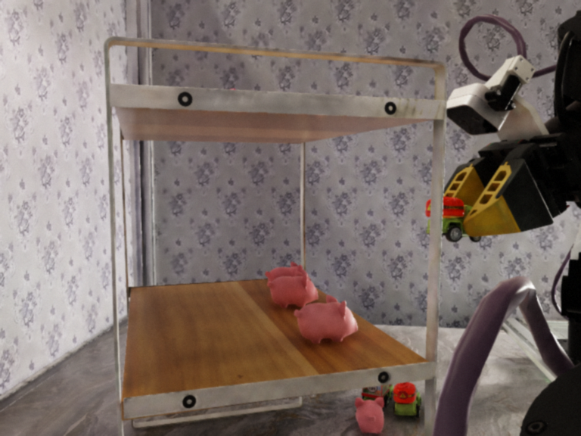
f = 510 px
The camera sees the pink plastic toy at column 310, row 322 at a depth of 14.7 inches.
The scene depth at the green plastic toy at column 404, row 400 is 23.3 inches.
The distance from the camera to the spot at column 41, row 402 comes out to 25.1 inches.
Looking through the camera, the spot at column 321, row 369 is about 13.0 inches away.
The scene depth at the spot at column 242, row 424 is 23.0 inches.
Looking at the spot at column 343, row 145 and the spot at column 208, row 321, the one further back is the spot at column 343, row 145.
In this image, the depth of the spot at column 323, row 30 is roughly 40.2 inches.
